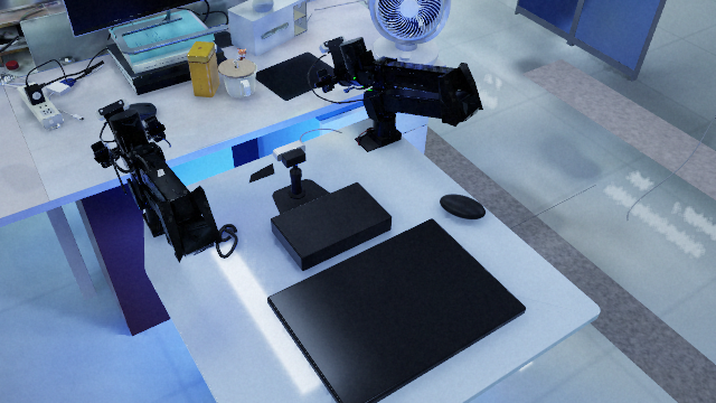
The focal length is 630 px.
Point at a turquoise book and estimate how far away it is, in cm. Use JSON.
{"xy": [184, 27], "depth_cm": 188.2}
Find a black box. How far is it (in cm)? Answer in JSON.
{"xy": [324, 233], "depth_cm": 133.9}
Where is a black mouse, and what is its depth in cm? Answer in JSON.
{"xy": [468, 206], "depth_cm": 142.1}
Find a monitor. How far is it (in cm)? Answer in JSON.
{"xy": [79, 21], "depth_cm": 165.1}
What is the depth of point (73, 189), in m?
1.483
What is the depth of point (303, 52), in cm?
197.5
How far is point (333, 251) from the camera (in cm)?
133.4
